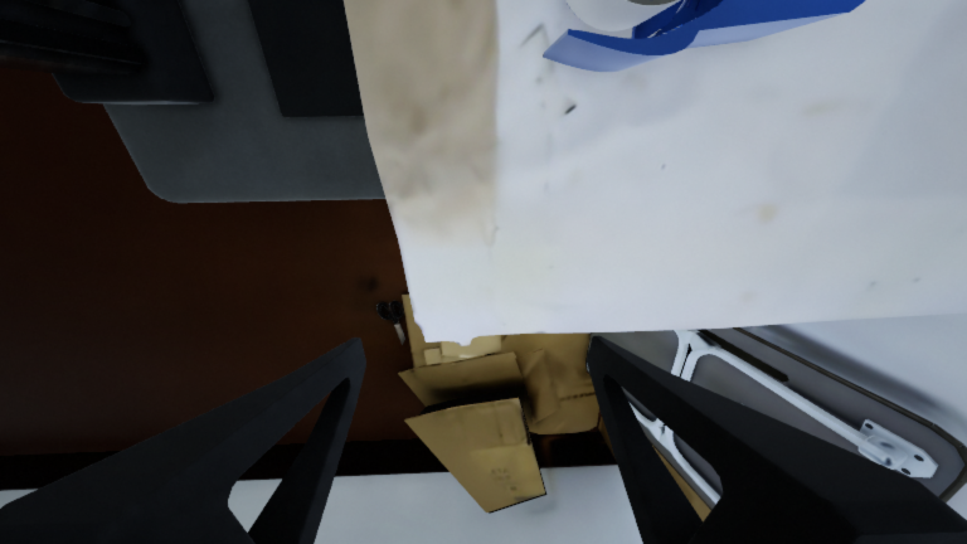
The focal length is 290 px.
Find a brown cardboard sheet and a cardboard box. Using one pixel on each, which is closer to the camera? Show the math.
Brown cardboard sheet: pixel (442, 375), depth ≈ 98.4 cm
Cardboard box: pixel (487, 460), depth ≈ 85.5 cm
Depths: 85.5 < 98.4
Closer to the camera: cardboard box
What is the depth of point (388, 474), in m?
1.051
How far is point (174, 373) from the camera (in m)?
0.968
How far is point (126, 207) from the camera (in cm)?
71.3
